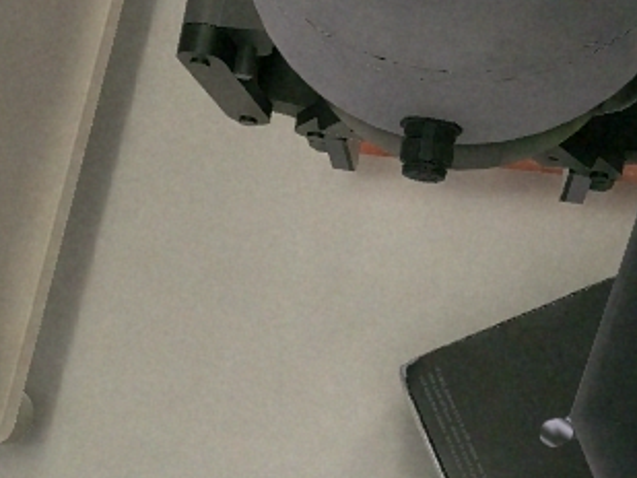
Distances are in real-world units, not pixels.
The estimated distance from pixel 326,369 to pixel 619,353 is 47 centimeters.
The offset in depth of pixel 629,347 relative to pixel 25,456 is -47 centimeters.
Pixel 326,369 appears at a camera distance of 66 centimeters.
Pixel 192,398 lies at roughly 67 centimeters from the camera.
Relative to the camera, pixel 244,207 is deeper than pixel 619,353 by 49 centimeters.
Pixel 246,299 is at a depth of 67 centimeters.
